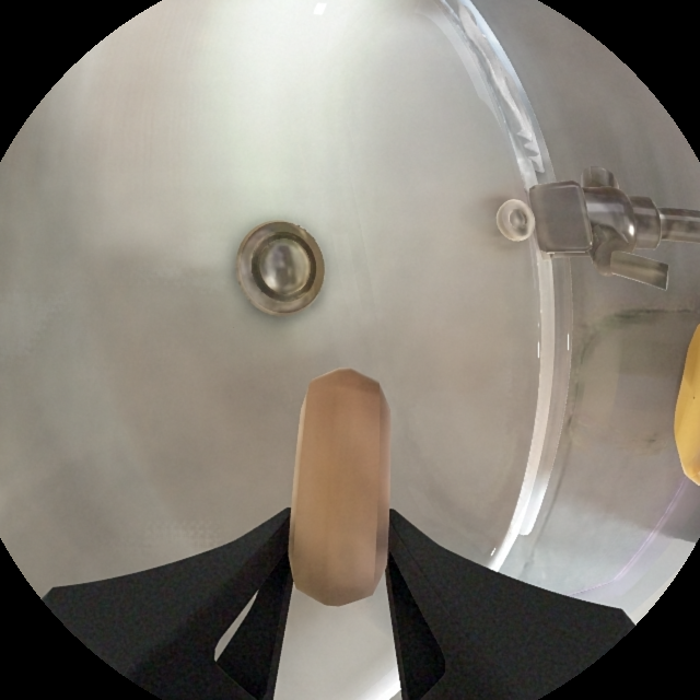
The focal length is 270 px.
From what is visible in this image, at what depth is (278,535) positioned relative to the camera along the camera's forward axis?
0.183 ft

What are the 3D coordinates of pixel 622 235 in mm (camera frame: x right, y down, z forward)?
(159, -67, 92)

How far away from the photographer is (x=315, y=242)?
176 millimetres

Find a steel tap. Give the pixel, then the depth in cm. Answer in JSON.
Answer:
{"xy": [630, 224], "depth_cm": 8.8}

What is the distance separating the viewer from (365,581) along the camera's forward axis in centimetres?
5.0

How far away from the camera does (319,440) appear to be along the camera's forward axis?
7.0cm

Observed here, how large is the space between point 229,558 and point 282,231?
16.9cm

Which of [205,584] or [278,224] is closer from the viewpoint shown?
[205,584]

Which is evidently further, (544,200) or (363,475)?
(544,200)

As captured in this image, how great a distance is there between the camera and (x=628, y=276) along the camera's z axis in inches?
3.70

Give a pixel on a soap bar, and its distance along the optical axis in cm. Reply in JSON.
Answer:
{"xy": [339, 445], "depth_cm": 6.7}

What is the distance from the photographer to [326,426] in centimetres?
7.1

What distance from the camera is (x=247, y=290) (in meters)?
0.15

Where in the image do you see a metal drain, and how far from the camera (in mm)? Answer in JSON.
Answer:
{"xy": [290, 271], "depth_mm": 163}

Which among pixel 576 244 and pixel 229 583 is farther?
pixel 576 244

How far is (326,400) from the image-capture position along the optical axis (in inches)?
2.97

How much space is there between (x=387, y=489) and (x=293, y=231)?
0.16 meters

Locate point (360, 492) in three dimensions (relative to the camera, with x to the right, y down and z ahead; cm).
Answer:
(0.3, 3.5, 6.2)

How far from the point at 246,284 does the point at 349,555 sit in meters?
0.14
